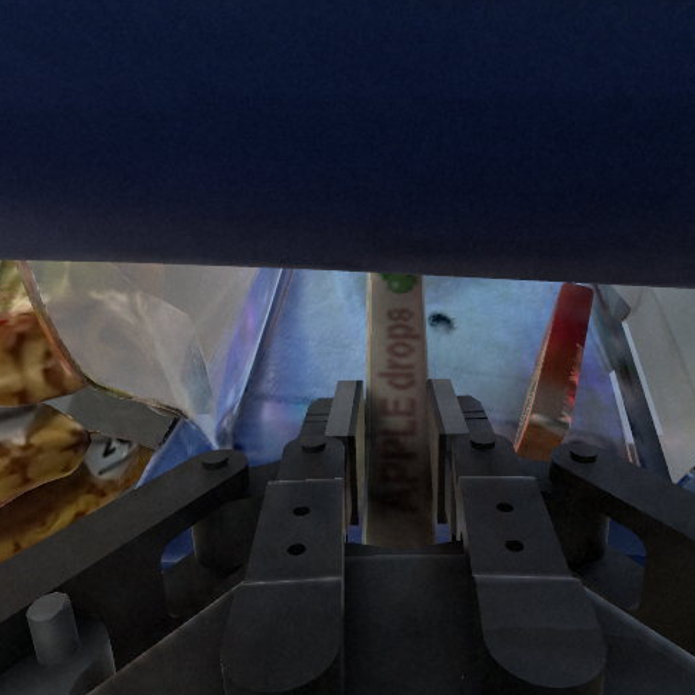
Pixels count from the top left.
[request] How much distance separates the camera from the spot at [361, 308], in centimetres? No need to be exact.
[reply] 25 cm
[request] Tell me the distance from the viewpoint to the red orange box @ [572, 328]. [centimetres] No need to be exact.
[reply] 18 cm
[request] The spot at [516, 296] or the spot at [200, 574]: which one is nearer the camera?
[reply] the spot at [200, 574]
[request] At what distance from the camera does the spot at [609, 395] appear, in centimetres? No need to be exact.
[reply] 20 cm
